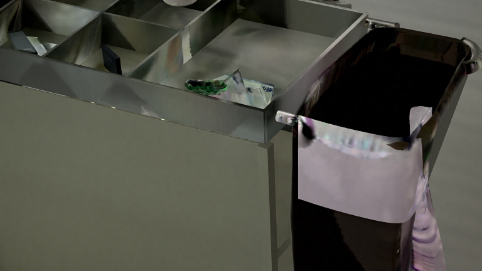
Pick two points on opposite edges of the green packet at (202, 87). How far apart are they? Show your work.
True span ≈ 8.2 cm
Edge pixels: (186, 87), (227, 87)
Span in the image = 227 − 186 = 41 px
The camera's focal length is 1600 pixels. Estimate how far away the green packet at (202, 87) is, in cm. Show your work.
Distance = focal length × true span ÷ span in the image = 1600 × 8.2 ÷ 41 = 320.0 cm
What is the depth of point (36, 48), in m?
3.484
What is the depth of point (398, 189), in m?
3.013
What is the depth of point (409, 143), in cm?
298.1
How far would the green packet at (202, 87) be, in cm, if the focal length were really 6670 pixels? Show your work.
Distance = focal length × true span ÷ span in the image = 6670 × 8.2 ÷ 41 = 1334.0 cm
